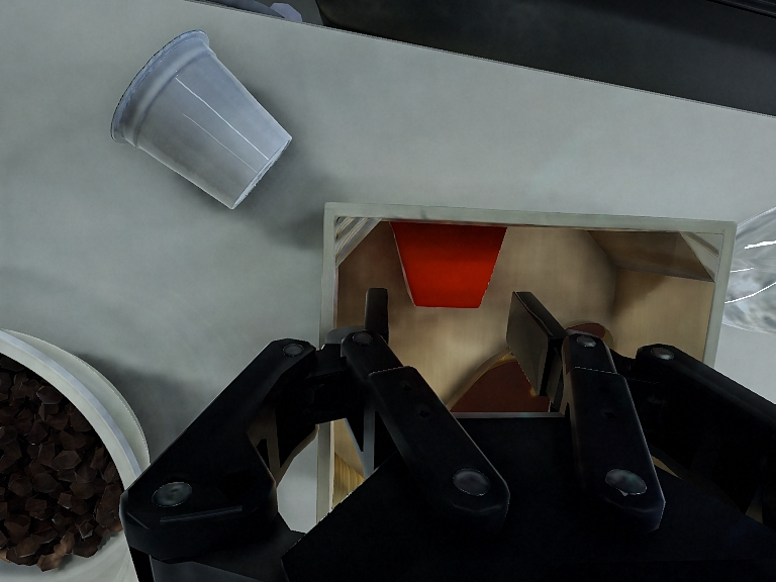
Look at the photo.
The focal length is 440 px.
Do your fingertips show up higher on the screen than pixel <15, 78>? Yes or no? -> No.
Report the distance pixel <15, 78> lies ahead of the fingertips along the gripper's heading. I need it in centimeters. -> 5 cm from the fingertips.
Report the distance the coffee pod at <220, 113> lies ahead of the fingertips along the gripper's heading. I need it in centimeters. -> 1 cm from the fingertips.
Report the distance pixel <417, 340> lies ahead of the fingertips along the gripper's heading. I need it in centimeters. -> 2 cm from the fingertips.
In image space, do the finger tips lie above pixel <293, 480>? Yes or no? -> Yes.
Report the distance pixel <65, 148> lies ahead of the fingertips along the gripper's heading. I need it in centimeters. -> 4 cm from the fingertips.
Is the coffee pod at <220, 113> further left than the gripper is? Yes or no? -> yes
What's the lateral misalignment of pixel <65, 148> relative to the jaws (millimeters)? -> I'd say 157 mm to the left.
